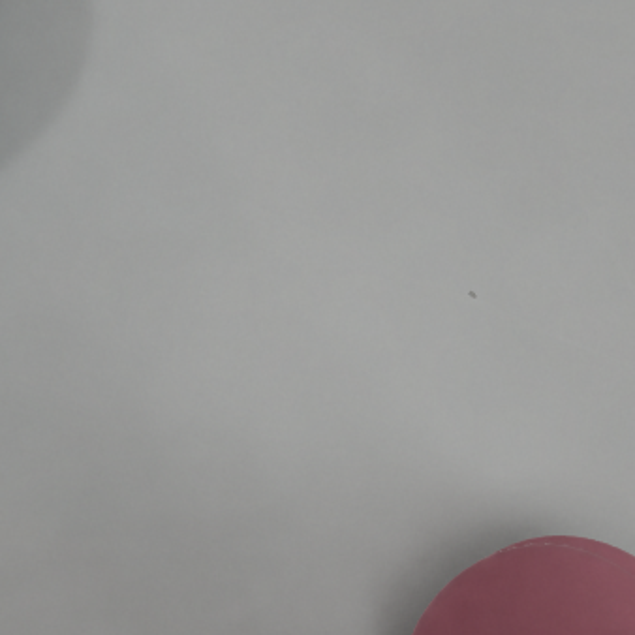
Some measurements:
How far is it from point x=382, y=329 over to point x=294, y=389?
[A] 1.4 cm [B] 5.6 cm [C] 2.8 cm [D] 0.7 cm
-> C
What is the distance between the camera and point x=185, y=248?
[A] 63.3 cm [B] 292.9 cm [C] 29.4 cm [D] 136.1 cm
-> C
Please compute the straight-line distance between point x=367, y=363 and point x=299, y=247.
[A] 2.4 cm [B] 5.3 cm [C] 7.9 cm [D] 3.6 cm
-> D
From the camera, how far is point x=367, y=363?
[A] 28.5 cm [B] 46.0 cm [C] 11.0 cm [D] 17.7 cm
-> A
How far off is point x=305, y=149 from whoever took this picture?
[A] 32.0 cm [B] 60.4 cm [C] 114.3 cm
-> A
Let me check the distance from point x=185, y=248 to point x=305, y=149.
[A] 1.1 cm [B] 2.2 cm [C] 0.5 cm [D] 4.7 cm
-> D
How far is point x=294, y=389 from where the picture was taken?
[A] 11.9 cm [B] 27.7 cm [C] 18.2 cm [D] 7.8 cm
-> B
